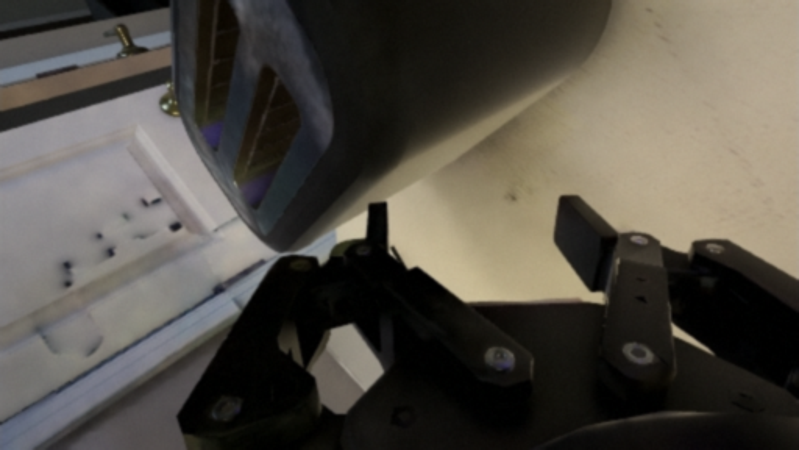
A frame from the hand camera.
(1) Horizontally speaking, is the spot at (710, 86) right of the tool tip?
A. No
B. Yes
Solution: B. Yes
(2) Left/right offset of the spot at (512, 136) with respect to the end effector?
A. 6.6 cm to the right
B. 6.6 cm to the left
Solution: A. 6.6 cm to the right
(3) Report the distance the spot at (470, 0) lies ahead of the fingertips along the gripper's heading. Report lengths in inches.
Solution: 0.8 in
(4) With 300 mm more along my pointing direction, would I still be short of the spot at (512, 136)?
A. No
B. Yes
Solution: A. No
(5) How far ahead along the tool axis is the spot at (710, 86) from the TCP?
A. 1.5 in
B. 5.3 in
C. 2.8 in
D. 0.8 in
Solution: C. 2.8 in
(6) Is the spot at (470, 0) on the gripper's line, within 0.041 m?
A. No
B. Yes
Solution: A. No
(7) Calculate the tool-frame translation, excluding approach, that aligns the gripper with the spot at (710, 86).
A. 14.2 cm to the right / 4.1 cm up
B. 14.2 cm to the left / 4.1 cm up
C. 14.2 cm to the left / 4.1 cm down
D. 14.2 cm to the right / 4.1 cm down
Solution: A. 14.2 cm to the right / 4.1 cm up
